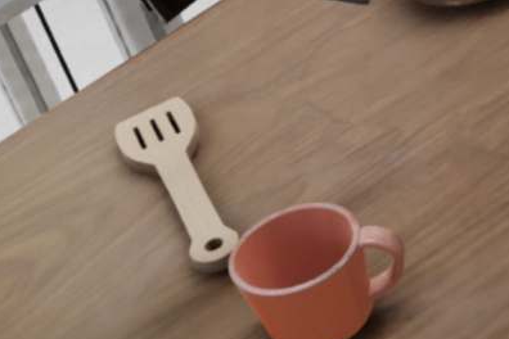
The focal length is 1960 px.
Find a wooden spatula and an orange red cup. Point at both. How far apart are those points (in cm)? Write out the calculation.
Wooden spatula: at (189, 198), depth ≈ 96.1 cm
Orange red cup: at (306, 262), depth ≈ 87.6 cm
Gap in the image plane ≈ 6.0 cm
Depth gap = 96.1 − 87.6 = 8.5 cm
Total distance = √(gap in the image plane² + depth gap²) = √(6.0² + 8.5²) = 10.4 cm
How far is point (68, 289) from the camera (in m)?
0.952
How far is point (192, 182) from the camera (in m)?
0.971
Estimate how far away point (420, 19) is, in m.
1.035
